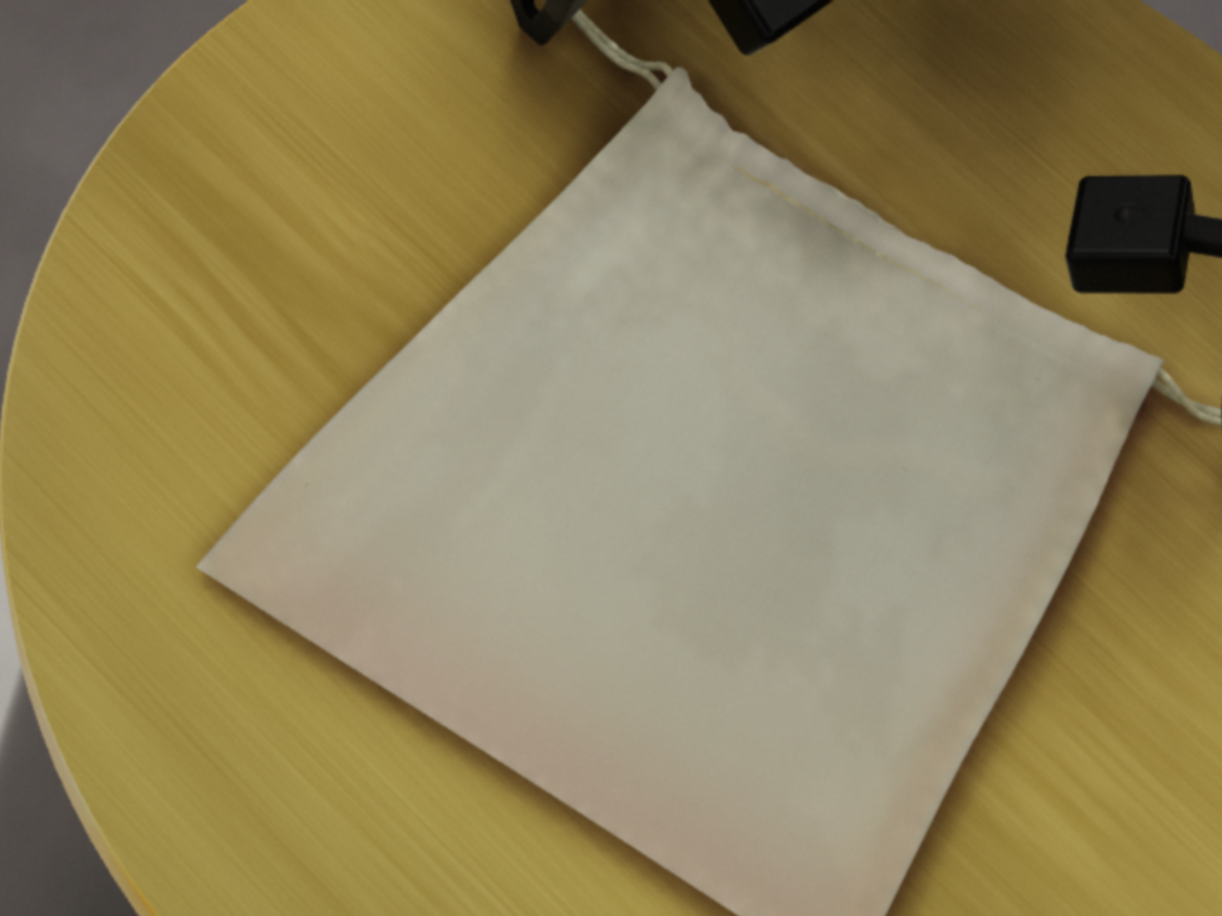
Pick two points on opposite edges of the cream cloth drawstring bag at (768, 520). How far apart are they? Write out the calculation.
True size ≈ 25.7 cm
Edge pixels: (440, 310), (1010, 676)
Size in the image = sqrt((1010 - 440)^2 + (676 - 310)^2) = 677 px
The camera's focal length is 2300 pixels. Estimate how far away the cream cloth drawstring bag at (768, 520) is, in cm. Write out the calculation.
Depth = focal length * true size / size in the image = 2300 * 25.7 / 677 = 87.3 cm
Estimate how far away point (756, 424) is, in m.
0.88
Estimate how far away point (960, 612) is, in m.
0.85
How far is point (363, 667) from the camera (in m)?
0.80
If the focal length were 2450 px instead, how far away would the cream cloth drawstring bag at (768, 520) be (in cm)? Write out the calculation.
Depth = focal length * true size / size in the image = 2450 * 25.7 / 677 = 93.0 cm
